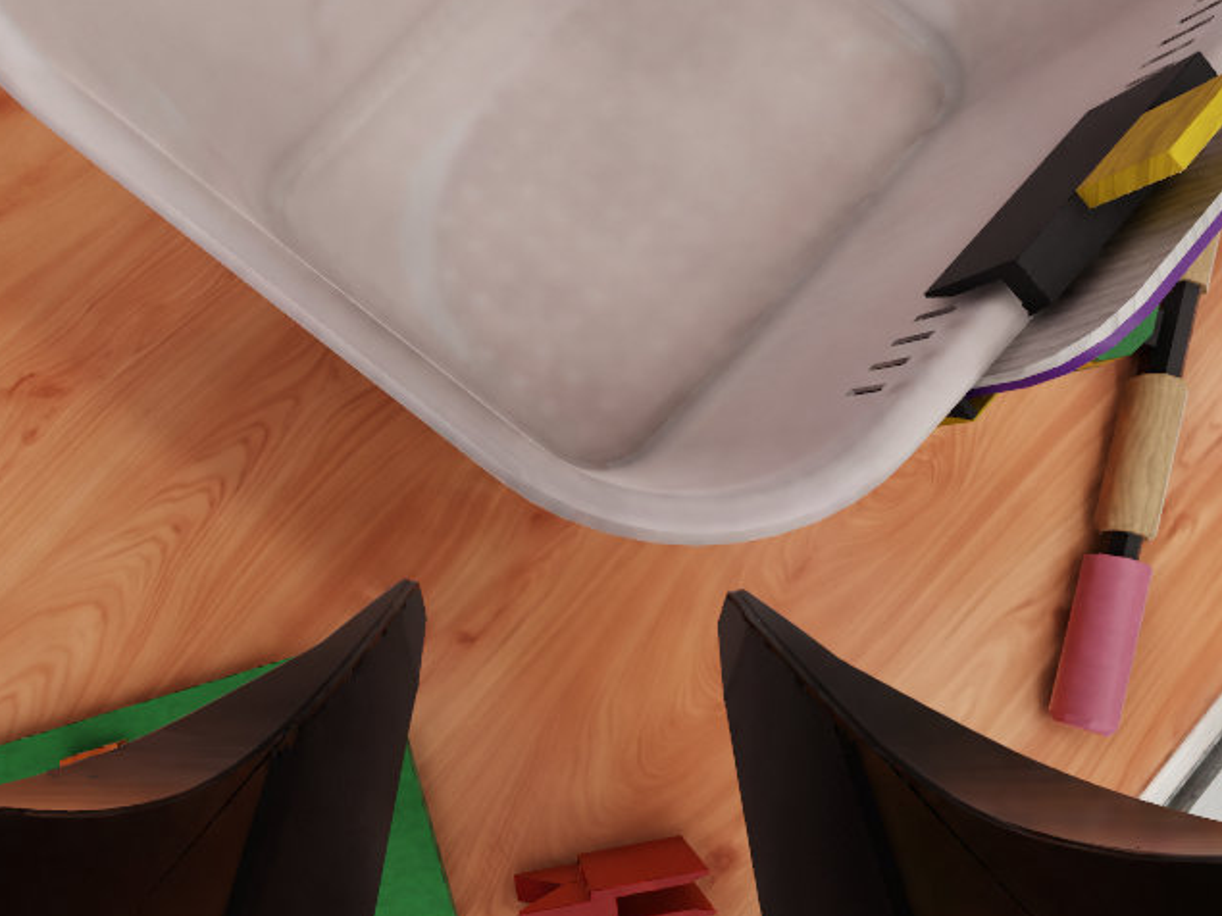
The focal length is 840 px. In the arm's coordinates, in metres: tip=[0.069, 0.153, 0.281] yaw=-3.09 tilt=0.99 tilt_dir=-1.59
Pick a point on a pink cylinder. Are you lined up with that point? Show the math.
Pink cylinder: at (1109, 661)
Where the gripper would land, going straight down: (514, 589)
Gap right in the picture ~ 0.247 m
Gap up in the picture ~ -0.027 m
Picture right, in the arm's axes = (cos(yaw), sin(yaw)) = (cos(-3.09), sin(-3.09)) = (-0.999, -0.052)
Picture up, in the arm's axes = (-sin(yaw), cos(yaw)) = (0.052, -0.999)
Move = gap right * picture right + gap up * picture up = 0.247 * (-0.999, -0.052) + (-0.027) * (0.052, -0.999) = (-0.248, 0.014) m
Goal = tip + move = (0.069, 0.153) + (-0.248, 0.014) = (-0.179, 0.167) m
Length of the move = sqrt((-0.248)**2 + 0.014**2) = 0.248 m
Lined up (within 0.02 m)? 0.248 >= 0.02, so no
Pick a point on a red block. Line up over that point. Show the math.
Red block: at (651, 897)
Where the gripper would land, going straight down: (514, 589)
Gap right in the picture ~ 0.054 m
Gap up in the picture ~ -0.118 m
Picture right, in the arm's axes = (cos(yaw), sin(yaw)) = (cos(-3.09), sin(-3.09)) = (-0.999, -0.052)
Picture up, in the arm's axes = (-sin(yaw), cos(yaw)) = (0.052, -0.999)
Move = gap right * picture right + gap up * picture up = 0.054 * (-0.999, -0.052) + (-0.118) * (0.052, -0.999) = (-0.060, 0.115) m
Goal = tip + move = (0.069, 0.153) + (-0.060, 0.115) = (0.009, 0.268) m
Length of the move = sqrt((-0.060)**2 + 0.115**2) = 0.130 m
Lined up before moving (within 0.02 m)? 0.130 >= 0.02, so no
